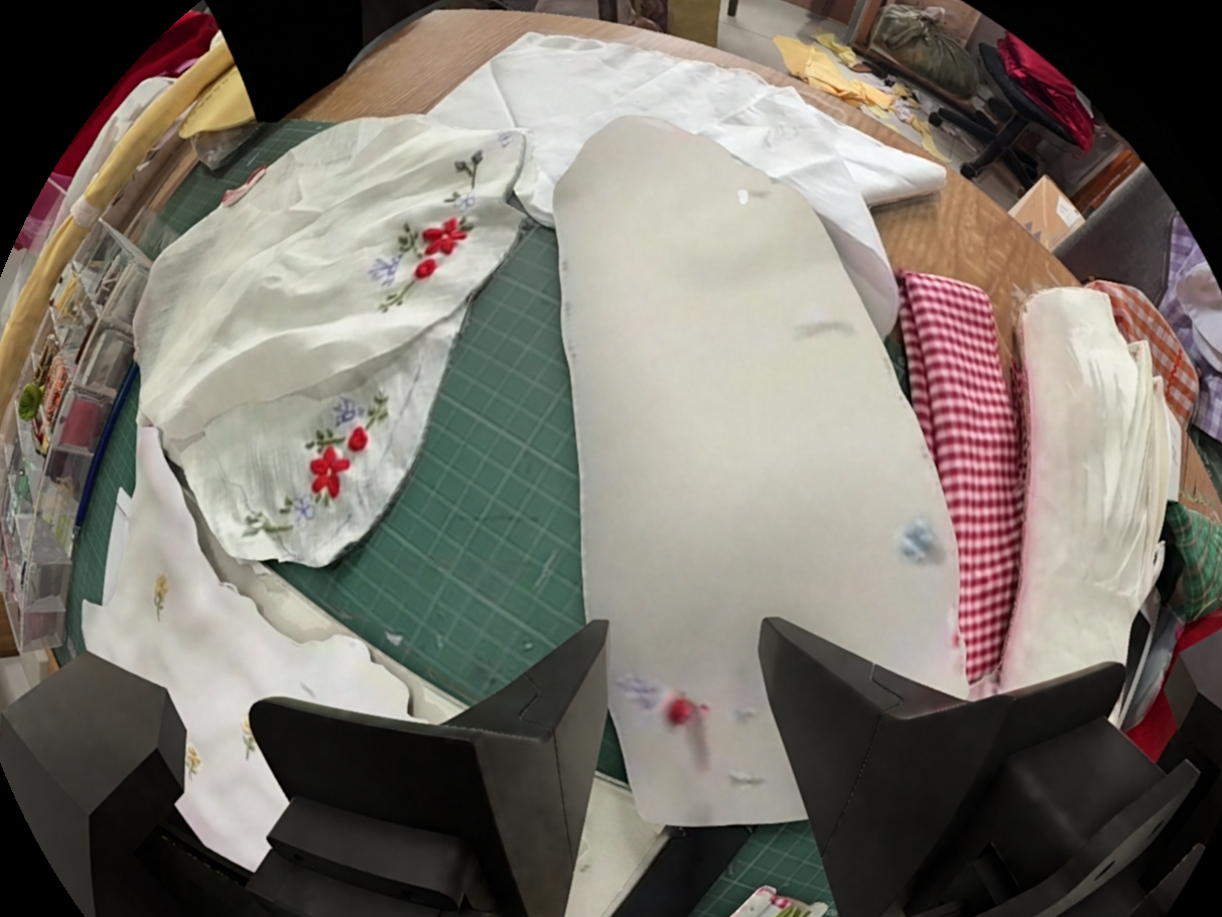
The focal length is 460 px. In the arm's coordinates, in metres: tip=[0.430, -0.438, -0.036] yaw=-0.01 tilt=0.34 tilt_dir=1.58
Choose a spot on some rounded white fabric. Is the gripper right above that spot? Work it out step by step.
Rounded white fabric: at (336, 237)
Where the gripper would land: (674, 619)
Offset right in the picture ≈ -0.146 m
Offset up in the picture ≈ 0.161 m
Picture right, in the arm's axes = (cos(yaw), sin(yaw)) = (cos(-0.01), sin(-0.01)) = (1.000, -0.010)
Picture up, in the arm's axes = (-sin(yaw), cos(yaw)) = (0.010, 1.000)
Move = offset right × picture right + offset up × picture up = -0.146 × (1.000, -0.010) + 0.161 × (0.010, 1.000) = (-0.144, 0.162) m
Target = tip + move = (0.430, -0.438) + (-0.144, 0.162) = (0.286, -0.276) m
Length of the move = √((-0.144)² + 0.162²) = 0.217 m
Lined up (within 0.02 m)? 0.217 ≥ 0.02, so no
